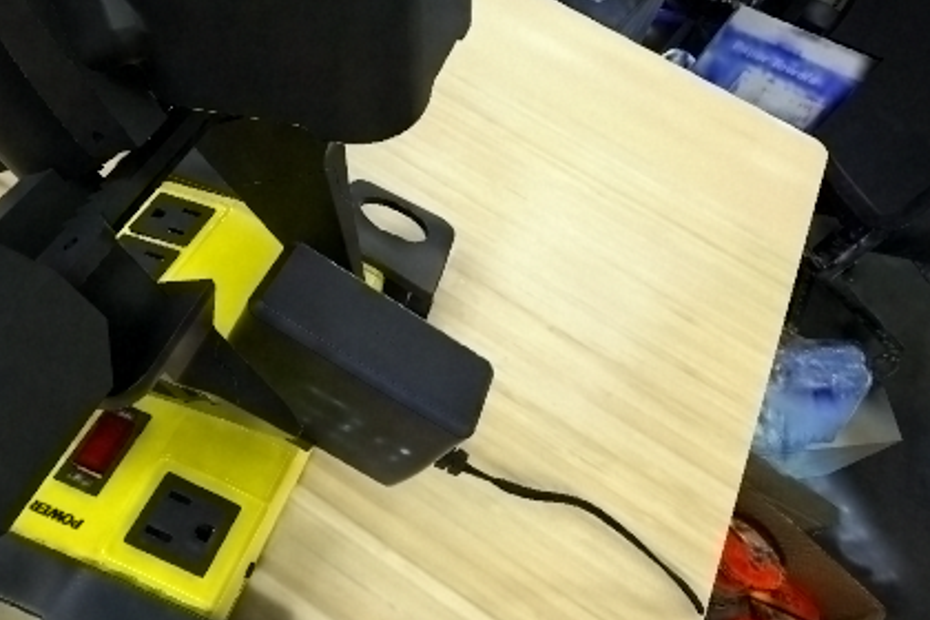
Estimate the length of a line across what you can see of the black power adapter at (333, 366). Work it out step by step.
Physical size ≈ 7.2 cm
Opposite edges: (244, 310), (458, 445)
Apparent size = √((458 - 244)² + (445 - 310)²) = 253 px
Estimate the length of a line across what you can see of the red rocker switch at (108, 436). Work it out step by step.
Physical size ≈ 2.0 cm
Opposite edges: (87, 469), (122, 416)
Apparent size = √((122 - 87)² + (469 - 416)²) = 64 px
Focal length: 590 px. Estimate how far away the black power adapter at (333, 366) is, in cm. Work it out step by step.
Distance = focal length × physical size / apparent size = 590 × 7.2 / 253 = 16.8 cm
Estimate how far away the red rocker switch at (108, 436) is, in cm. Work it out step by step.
Distance = focal length × physical size / apparent size = 590 × 2.0 / 64 = 18.4 cm
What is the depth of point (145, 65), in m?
0.090
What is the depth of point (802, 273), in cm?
152.3
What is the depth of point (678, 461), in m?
0.294
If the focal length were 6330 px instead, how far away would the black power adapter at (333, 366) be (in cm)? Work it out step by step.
Distance = focal length × physical size / apparent size = 6330 × 7.2 / 253 = 180.1 cm
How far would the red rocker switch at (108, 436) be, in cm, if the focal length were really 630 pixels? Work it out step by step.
Distance = focal length × physical size / apparent size = 630 × 2.0 / 64 = 19.7 cm
